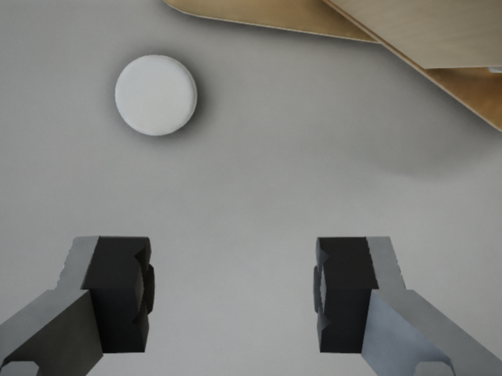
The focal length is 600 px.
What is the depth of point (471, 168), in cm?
23.0
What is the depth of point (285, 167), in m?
0.230
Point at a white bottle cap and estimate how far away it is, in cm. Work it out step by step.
Position in the image: (154, 104)
Edge pixels: (115, 95), (197, 95)
Size in the image = 197 - 115 = 82 px
Real size ≈ 2.9 cm
Distance from the camera = focal length · real size / size in the image = 600 · 2.9 / 82 = 21.2 cm
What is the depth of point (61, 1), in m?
0.217
